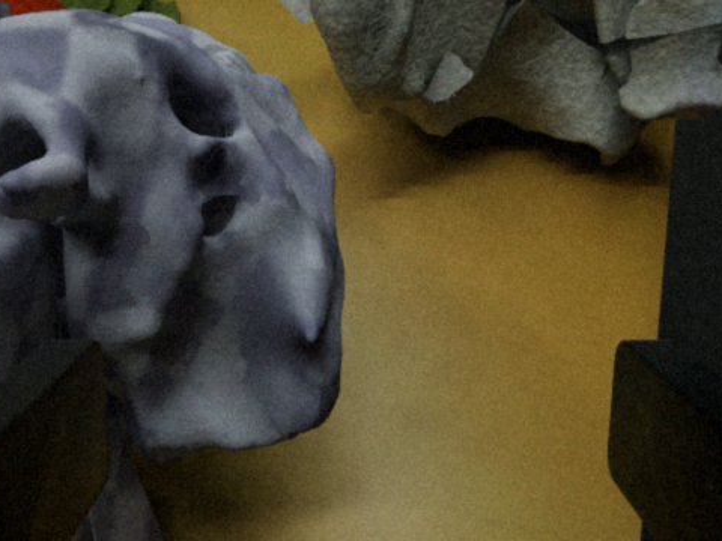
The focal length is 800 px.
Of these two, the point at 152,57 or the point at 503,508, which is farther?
the point at 503,508

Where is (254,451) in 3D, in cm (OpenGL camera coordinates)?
(-3.6, -6.1, -26.9)

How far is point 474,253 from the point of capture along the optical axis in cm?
33.7

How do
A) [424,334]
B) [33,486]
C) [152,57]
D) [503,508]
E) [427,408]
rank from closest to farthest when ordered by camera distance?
1. [33,486]
2. [152,57]
3. [503,508]
4. [427,408]
5. [424,334]

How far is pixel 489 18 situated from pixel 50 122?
0.216 meters

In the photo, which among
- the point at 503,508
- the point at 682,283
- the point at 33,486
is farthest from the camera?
the point at 682,283

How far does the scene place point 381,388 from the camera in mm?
290

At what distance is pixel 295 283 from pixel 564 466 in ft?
0.498

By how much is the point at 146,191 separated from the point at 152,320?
0.028 metres

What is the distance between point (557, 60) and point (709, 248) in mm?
1168

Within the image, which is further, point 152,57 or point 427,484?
point 427,484

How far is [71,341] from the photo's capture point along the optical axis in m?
0.107

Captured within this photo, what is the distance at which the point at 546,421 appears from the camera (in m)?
0.288

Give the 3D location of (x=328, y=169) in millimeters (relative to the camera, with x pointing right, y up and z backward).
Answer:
(-8, 25, -196)

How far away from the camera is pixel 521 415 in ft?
0.947

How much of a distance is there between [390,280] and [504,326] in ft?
0.160

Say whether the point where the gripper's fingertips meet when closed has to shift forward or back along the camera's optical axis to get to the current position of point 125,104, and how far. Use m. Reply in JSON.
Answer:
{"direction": "forward", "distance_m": 0.031}

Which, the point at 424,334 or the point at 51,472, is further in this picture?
the point at 424,334

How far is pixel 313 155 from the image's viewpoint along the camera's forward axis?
19.5 centimetres

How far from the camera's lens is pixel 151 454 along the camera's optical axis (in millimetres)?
205

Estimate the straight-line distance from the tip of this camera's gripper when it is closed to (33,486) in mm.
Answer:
51

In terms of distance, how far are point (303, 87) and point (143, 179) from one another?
0.245 meters

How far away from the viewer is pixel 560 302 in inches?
12.76

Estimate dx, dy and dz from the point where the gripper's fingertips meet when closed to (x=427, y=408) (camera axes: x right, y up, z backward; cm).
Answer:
(2.5, -2.9, -16.3)

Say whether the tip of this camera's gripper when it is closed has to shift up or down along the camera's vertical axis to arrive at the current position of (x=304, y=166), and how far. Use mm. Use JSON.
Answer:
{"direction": "up", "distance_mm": 46}

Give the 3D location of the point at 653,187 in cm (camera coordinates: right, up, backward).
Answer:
(13.6, 3.9, -37.4)

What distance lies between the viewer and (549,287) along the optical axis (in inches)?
12.94
